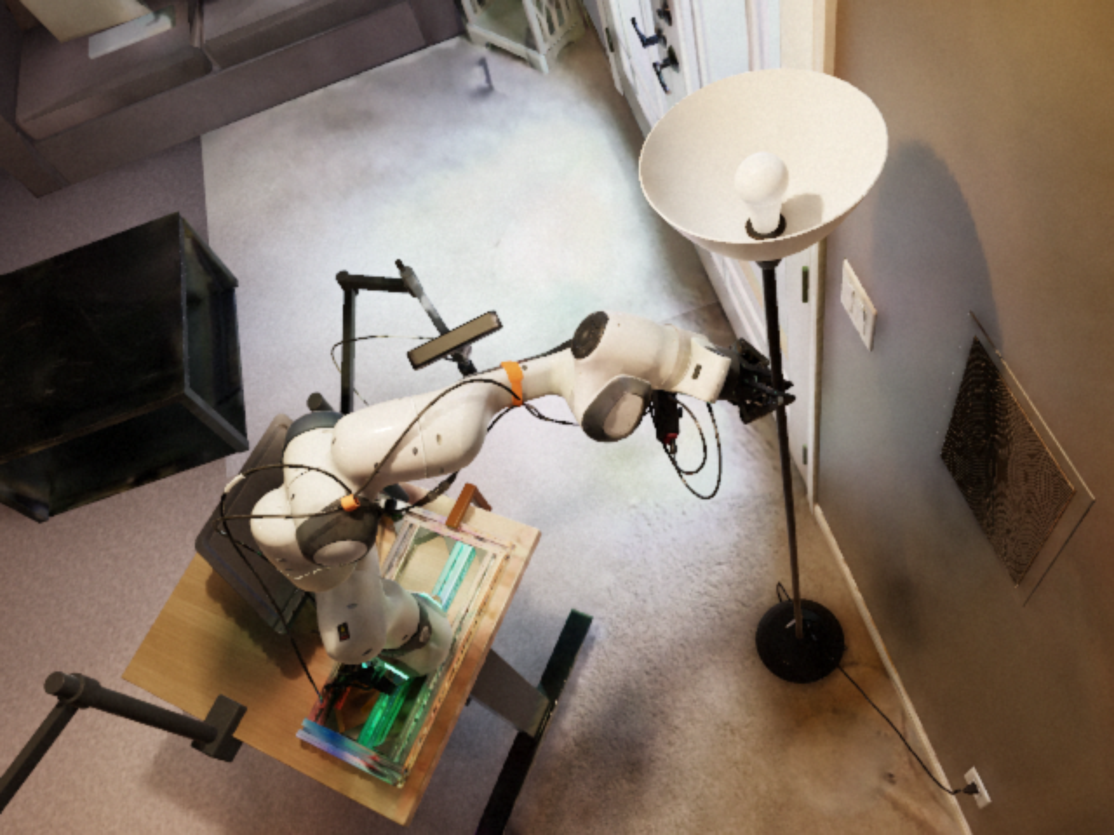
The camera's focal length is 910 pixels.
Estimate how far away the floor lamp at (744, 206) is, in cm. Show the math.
True span ≈ 21.3 cm
Edges: (639, 160), (820, 240)
Span in pixels = √((820 − 639)² + (240 − 160)²) = 198 px
Depth = focal length × true span ÷ span in pixels = 910 × 21.3 ÷ 198 = 97.9 cm
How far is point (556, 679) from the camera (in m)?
2.374
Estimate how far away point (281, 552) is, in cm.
124.7
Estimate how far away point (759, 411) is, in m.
1.267
